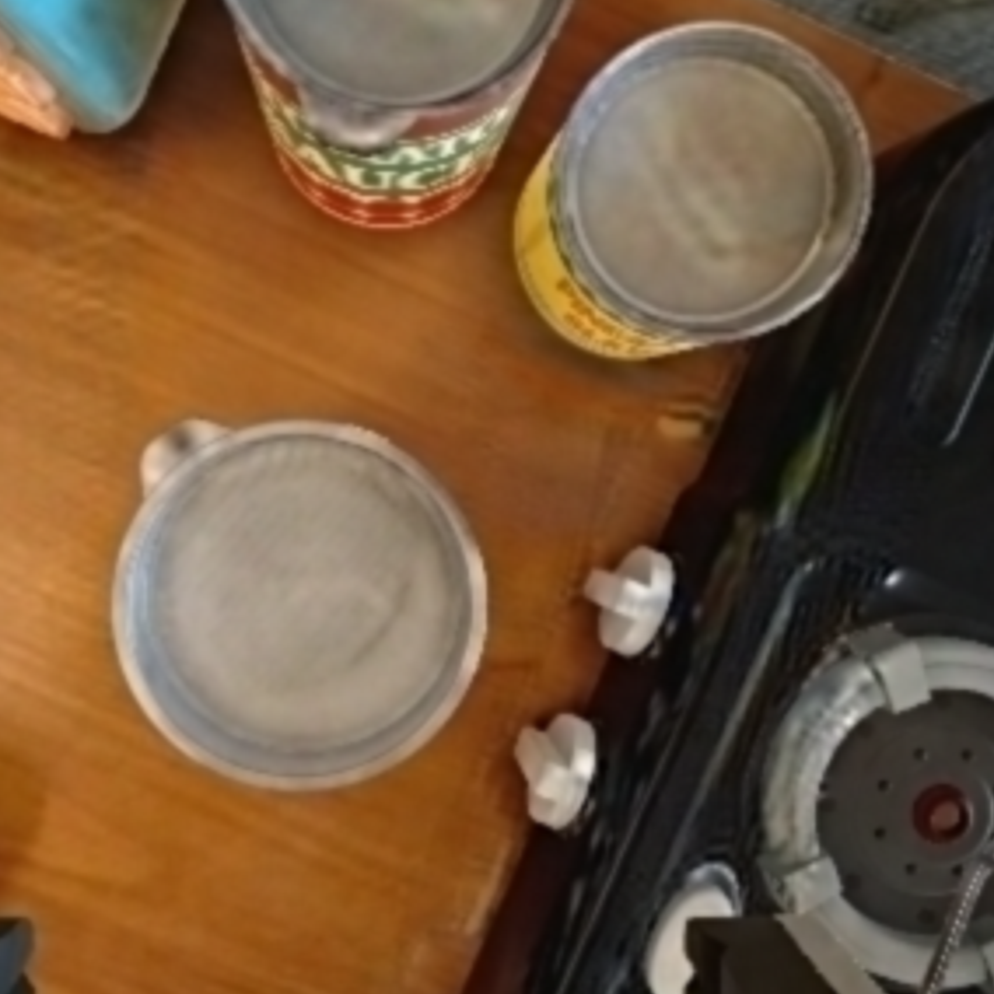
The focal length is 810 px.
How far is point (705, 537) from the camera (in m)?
0.201
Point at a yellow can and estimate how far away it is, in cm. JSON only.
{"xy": [610, 225], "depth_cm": 17.8}
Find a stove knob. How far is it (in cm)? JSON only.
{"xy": [561, 782], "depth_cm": 19.9}
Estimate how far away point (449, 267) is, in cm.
22.6
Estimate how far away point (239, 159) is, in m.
0.223
